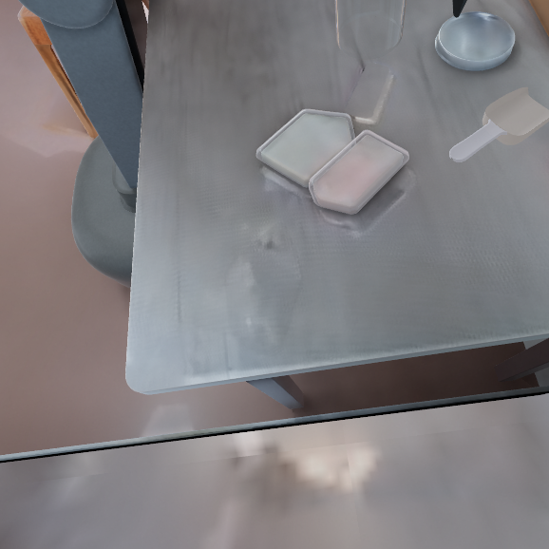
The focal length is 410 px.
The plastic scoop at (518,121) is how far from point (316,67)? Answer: Roughly 26.1 cm in a straight line.
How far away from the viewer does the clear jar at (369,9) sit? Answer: Looks like 47.1 cm.
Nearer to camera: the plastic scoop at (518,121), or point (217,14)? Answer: Looks like the plastic scoop at (518,121).
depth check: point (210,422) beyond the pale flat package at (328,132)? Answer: yes
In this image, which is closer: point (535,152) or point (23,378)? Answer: The closer one is point (535,152).
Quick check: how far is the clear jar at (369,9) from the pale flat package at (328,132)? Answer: 15.3 cm or so.
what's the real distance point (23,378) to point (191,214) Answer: Best guess: 107.5 cm.
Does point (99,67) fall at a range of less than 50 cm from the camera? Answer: no
